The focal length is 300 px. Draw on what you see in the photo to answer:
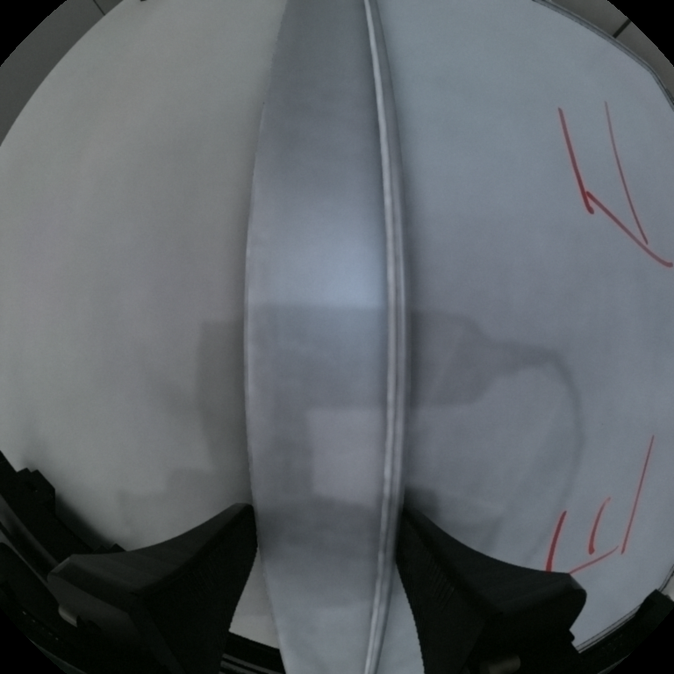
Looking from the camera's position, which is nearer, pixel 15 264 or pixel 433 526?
pixel 433 526

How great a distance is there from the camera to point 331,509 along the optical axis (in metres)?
0.089

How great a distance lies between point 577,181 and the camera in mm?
92

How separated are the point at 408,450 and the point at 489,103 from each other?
0.490 feet

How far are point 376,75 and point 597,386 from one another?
6.21 inches

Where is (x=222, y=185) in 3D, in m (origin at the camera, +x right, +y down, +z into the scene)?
(-0.047, -0.062, 0.104)

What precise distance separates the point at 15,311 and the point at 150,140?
0.133m

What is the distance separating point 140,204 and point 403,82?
12.7cm

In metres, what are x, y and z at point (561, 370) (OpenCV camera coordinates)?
(0.087, 0.013, 0.092)

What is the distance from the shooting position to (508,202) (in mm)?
92

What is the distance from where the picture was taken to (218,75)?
0.343 ft

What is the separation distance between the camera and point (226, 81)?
105 mm

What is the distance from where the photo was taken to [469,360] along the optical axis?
0.303 feet

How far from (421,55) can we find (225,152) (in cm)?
10.4

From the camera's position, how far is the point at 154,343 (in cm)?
10.4

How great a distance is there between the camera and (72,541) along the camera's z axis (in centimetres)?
8.3

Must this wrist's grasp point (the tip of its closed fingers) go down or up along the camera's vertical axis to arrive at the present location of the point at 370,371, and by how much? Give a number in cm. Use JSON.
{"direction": "up", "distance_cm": 5.9}

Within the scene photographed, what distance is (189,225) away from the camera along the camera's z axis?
104mm

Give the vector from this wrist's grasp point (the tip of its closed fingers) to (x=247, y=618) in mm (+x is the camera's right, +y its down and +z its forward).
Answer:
(-45, 81, 11)

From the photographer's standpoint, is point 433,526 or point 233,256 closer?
point 433,526

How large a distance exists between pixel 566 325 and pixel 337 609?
149 mm

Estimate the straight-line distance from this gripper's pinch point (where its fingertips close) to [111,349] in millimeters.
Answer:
115

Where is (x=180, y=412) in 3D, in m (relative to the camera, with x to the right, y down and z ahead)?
(-0.062, 0.030, 0.104)

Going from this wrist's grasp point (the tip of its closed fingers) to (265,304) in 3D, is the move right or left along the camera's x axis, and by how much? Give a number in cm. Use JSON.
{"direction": "left", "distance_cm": 1.8}
